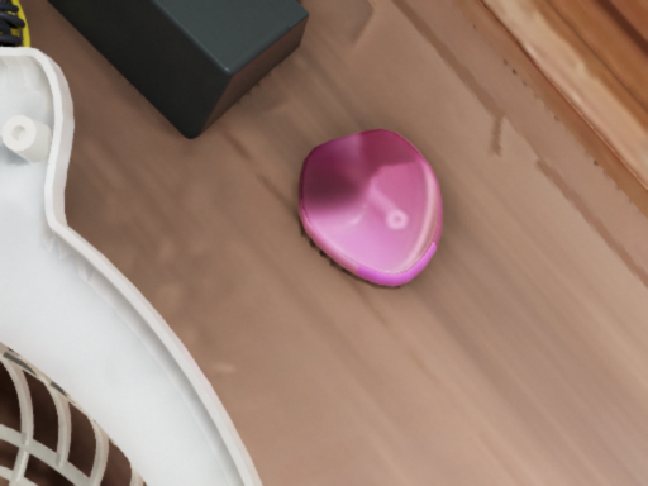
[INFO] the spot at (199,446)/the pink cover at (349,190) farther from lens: The pink cover at (349,190)
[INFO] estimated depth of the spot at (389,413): 48.1cm
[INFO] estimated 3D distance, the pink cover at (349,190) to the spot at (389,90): 3.8cm
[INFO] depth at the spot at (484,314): 48.7cm
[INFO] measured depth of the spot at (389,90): 50.3cm
